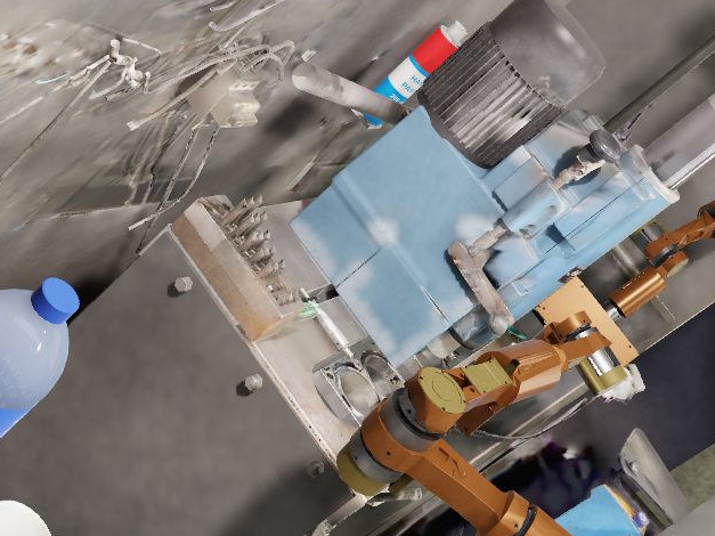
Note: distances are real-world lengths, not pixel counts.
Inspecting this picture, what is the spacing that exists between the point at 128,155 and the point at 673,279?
1.137 meters

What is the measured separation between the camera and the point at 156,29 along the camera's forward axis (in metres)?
1.170

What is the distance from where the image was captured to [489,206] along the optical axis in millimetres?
1440

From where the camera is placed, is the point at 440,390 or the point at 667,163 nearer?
the point at 440,390

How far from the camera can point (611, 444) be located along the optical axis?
2.791m

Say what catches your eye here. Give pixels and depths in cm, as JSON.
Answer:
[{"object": "green micrometer", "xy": [332, 329], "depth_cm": 143.5}, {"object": "block", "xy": [195, 229], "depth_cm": 131.0}, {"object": "lever", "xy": [468, 262], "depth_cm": 144.6}]

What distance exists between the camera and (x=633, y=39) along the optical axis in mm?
2022

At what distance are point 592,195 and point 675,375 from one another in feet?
4.759

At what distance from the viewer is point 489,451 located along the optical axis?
2267 millimetres

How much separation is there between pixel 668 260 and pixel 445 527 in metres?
1.316

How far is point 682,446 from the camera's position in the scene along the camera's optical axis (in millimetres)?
2716

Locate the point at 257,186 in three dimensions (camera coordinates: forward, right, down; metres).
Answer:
(1.851, -0.176, -0.143)

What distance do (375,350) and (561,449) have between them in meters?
1.343

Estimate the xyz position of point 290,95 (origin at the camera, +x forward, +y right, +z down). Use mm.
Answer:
(1580, -101, -258)

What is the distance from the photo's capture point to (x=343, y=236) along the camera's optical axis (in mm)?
1532

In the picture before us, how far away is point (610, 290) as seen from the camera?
210.8 centimetres

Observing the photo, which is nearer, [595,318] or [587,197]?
[587,197]

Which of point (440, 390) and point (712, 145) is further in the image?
point (712, 145)
